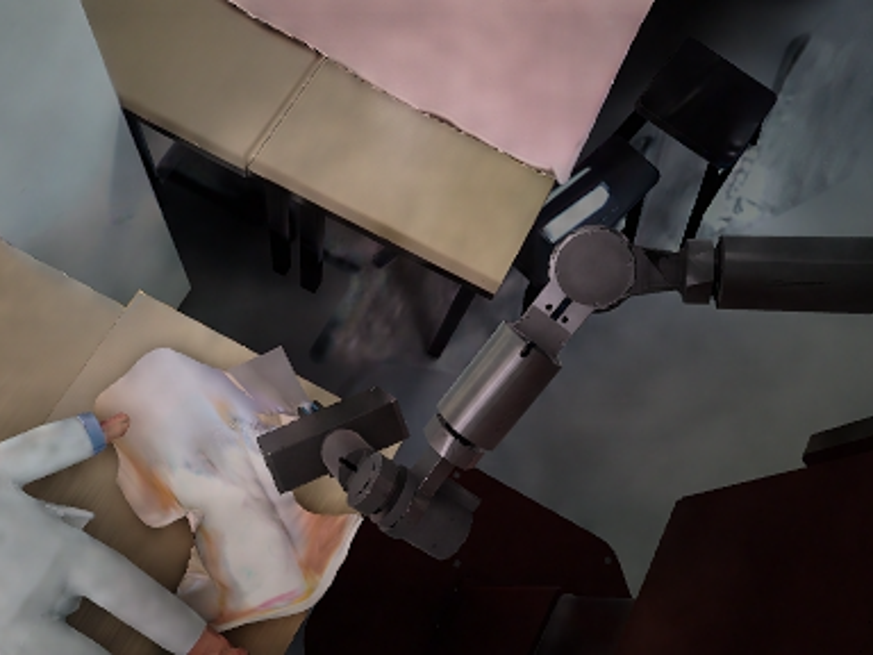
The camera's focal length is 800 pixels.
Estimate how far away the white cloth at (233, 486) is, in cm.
98.6
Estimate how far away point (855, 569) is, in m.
0.392
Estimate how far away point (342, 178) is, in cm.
115.7
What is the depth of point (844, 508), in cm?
42.8
